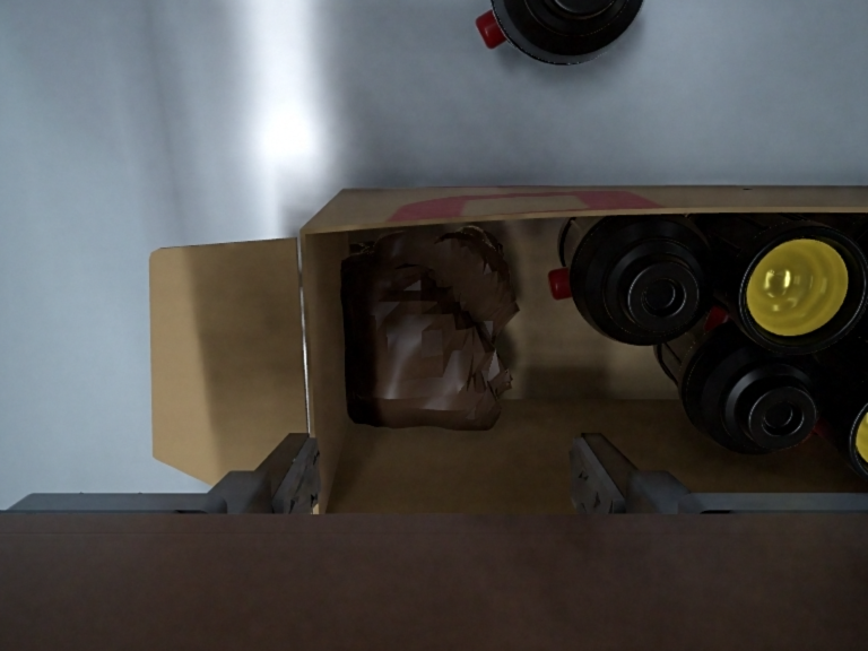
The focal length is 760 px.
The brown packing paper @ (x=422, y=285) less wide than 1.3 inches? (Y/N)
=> N
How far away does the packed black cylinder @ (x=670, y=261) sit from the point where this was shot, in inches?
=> 7.5 inches
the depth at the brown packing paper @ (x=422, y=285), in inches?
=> 9.2 inches
